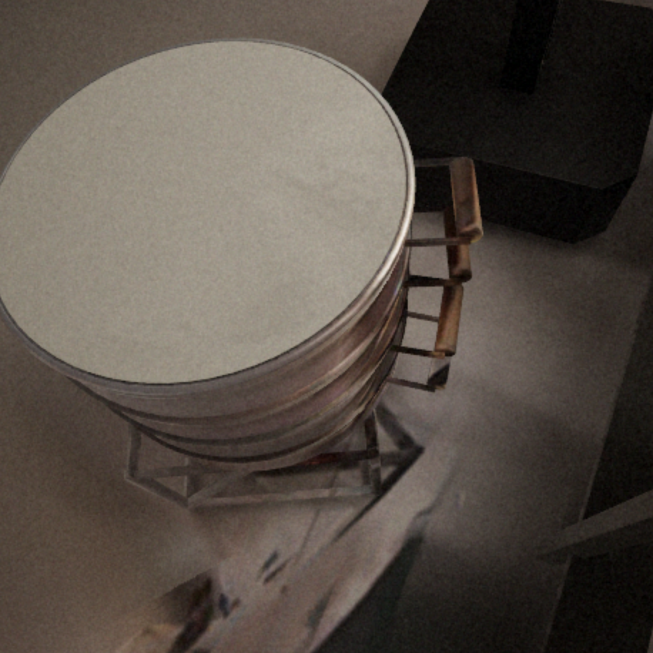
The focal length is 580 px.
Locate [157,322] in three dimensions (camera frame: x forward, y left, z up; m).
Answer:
(0.601, 0.176, 0.004)

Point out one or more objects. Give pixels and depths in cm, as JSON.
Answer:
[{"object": "metal stand", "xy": [139, 479], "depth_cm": 96.3}, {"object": "steamer tray", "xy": [348, 367], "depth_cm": 69.2}]

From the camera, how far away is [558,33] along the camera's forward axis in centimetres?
143.6

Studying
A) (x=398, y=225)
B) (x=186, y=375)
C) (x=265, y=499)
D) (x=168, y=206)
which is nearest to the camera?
(x=186, y=375)

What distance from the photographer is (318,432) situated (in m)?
0.826

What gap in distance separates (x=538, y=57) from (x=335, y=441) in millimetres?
967

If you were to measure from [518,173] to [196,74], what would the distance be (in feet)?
2.592

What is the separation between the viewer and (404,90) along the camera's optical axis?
1.402 meters

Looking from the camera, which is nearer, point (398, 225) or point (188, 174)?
point (398, 225)

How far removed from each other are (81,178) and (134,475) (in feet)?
1.613

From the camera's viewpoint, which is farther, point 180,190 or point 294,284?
point 180,190

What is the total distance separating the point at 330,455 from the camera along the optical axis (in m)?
0.930

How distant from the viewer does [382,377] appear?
863 mm

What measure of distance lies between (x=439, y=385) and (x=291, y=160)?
41.9 cm

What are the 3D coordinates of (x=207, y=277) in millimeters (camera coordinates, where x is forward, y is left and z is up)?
(619, 128, 53)

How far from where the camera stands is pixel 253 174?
67.5cm

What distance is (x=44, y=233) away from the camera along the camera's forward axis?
667mm

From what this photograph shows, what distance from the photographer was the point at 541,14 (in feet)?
3.883
